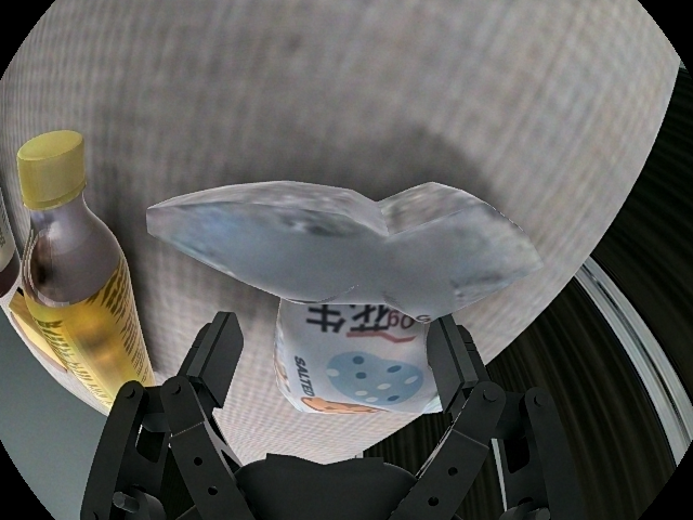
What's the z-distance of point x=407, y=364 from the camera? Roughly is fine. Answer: 12 cm
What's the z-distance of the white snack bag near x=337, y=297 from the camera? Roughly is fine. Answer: 9 cm
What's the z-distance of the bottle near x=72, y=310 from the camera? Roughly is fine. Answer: 6 cm
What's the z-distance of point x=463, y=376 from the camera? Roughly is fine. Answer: 8 cm
